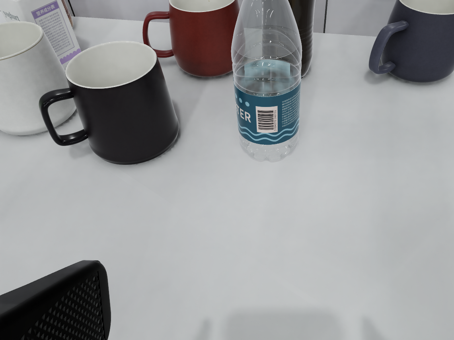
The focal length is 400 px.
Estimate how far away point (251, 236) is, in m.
0.34
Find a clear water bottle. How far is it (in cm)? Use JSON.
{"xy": [278, 57], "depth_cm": 31.0}
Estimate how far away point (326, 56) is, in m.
0.53
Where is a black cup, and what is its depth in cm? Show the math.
Pixel: (124, 98)
Edges: (46, 127), (167, 88)
Size in the image = sqrt((167 - 46)^2 + (127 - 88)^2) = 127 px
Actual size ≈ 11.5 cm
Distance = focal length * actual size / size in the image = 400 * 11.5 / 127 = 36.2 cm
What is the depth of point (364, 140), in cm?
41.3
